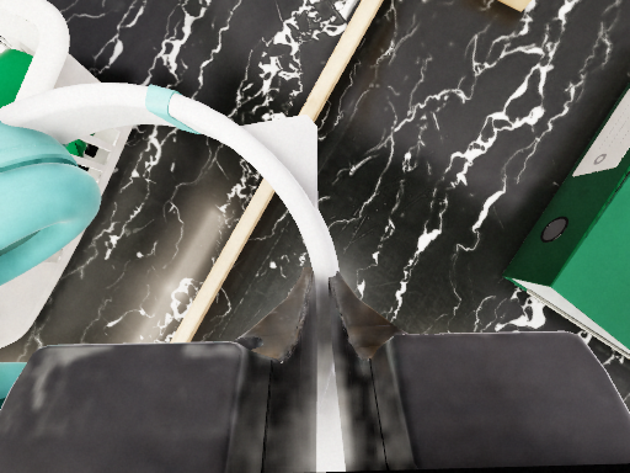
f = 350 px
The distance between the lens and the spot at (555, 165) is 34.8 centimeters.
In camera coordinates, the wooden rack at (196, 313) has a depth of 31.0 centimeters.
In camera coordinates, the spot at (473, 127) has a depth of 35.2 centimeters.
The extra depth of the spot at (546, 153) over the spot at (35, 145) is 21.5 centimeters.
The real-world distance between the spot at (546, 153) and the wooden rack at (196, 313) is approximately 36.8 centimeters.
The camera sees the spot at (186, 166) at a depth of 36.0 centimeters.
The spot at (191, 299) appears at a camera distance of 35.7 centimeters.
